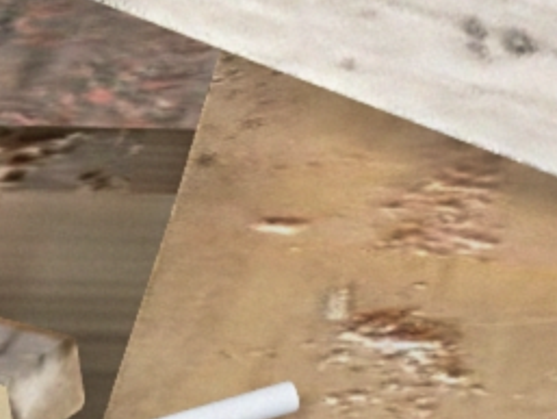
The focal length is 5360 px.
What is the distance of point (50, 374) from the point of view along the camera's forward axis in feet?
4.619

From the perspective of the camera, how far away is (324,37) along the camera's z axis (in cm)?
140.2

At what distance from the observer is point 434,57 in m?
1.386

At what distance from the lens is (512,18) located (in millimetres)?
1375

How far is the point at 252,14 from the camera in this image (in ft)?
4.637

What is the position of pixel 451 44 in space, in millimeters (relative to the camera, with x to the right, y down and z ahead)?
(45, -42, 1383)

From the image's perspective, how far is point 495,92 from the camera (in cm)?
137.6

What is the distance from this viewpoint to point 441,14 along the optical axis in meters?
1.386

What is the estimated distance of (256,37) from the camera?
4.633 feet

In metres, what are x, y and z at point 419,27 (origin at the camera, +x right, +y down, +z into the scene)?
(0.036, -0.047, 1.388)

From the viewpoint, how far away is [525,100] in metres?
1.372
